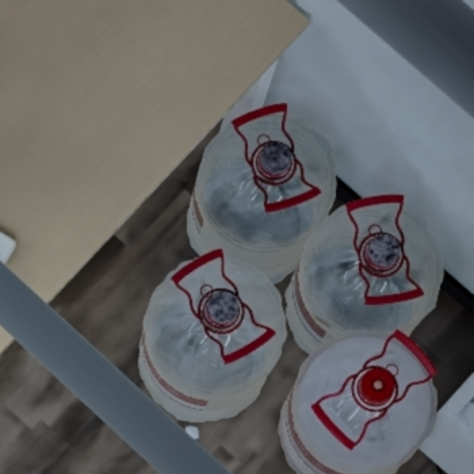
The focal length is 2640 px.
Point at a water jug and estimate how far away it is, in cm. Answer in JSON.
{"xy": [339, 400], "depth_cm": 481.0}
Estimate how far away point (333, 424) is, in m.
4.776
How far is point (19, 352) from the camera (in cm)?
528.5
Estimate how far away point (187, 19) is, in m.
4.641
